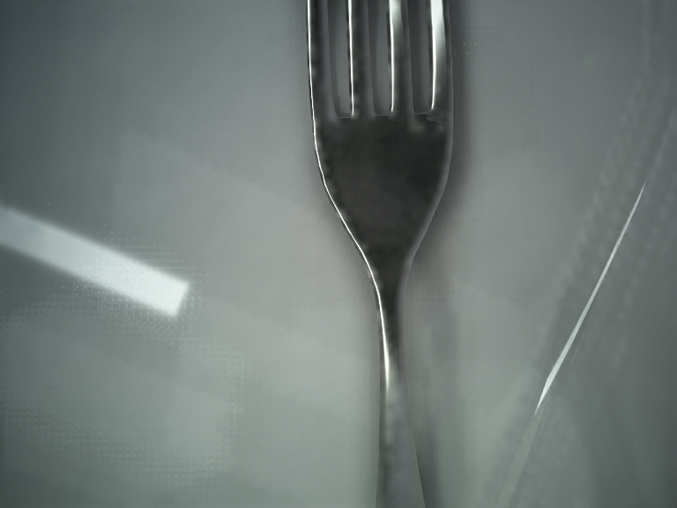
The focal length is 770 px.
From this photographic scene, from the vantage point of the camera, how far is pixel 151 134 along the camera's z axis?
0.433 ft

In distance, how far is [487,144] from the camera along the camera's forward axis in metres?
0.13

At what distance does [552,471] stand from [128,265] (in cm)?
9.1

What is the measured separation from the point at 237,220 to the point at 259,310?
18 millimetres

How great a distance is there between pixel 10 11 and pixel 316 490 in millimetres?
106

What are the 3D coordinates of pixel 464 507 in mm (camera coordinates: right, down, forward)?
(26, 53, 162)

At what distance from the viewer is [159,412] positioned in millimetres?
152

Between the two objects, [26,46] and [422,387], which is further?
[422,387]

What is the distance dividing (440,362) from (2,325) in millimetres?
83

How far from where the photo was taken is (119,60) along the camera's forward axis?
12.7cm

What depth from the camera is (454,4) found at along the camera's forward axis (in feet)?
0.41

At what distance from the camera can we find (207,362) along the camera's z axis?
0.486ft

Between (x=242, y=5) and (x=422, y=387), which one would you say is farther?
(x=422, y=387)

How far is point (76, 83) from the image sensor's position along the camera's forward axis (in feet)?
0.42

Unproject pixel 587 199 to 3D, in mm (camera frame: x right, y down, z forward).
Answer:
(44, -10, 138)

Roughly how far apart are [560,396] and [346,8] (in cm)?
8.3

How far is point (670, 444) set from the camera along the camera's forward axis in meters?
0.12

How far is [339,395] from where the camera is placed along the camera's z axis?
0.15 meters

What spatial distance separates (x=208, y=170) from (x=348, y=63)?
0.100ft

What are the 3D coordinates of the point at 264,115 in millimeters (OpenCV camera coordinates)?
(-13, -23, 131)
